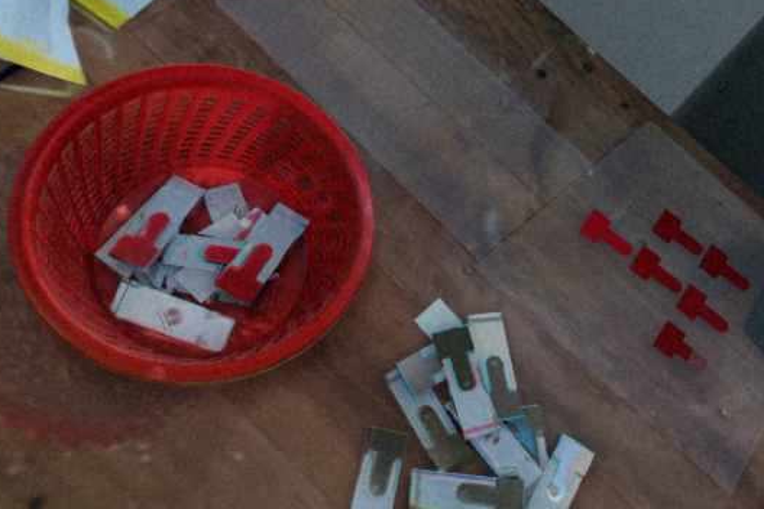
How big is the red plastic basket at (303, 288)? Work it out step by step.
Real size ≈ 17.3 cm
Edges: (7, 224), (374, 224)
Apparent size = 374 − 7 = 367 px
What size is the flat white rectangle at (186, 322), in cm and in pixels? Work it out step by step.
Real size ≈ 6.5 cm
Edges: (114, 296), (228, 338)
Apparent size = √((228 − 114)² + (338 − 296)²) = 121 px
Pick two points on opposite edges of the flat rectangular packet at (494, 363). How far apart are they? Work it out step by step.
Real size ≈ 6.5 cm
Edges: (483, 314), (507, 420)
Apparent size = √((507 − 483)² + (420 − 314)²) = 109 px
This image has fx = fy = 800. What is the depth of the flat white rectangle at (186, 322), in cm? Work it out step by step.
Distance = focal length × real size / apparent size = 800 × 6.5 / 121 = 43.0 cm
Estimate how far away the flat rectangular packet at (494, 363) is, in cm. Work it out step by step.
Distance = focal length × real size / apparent size = 800 × 6.5 / 109 = 47.7 cm
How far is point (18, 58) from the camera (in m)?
0.446
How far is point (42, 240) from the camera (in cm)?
39.1
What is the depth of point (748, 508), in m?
0.487
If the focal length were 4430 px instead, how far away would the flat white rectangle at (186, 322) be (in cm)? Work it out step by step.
Distance = focal length × real size / apparent size = 4430 × 6.5 / 121 = 238.0 cm
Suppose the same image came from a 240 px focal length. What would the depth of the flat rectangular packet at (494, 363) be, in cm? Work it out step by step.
Distance = focal length × real size / apparent size = 240 × 6.5 / 109 = 14.3 cm
